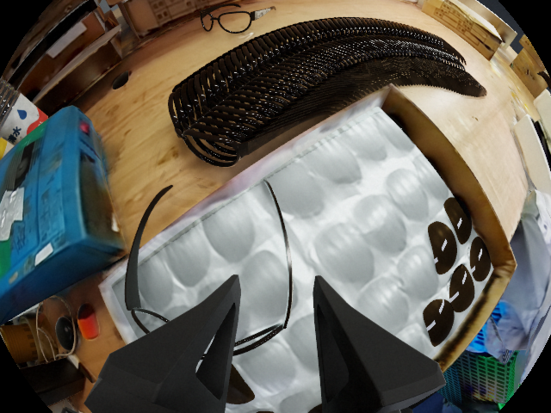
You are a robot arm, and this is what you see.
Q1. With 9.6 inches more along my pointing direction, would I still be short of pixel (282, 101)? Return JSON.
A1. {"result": false}

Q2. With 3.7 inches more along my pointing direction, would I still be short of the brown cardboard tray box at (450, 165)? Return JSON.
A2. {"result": true}

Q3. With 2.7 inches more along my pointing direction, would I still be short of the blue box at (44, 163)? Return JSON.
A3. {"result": false}

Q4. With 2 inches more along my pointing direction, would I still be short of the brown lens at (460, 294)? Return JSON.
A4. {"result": false}

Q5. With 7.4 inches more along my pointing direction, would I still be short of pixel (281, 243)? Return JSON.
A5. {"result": false}

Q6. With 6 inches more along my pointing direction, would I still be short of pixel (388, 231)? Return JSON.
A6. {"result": false}

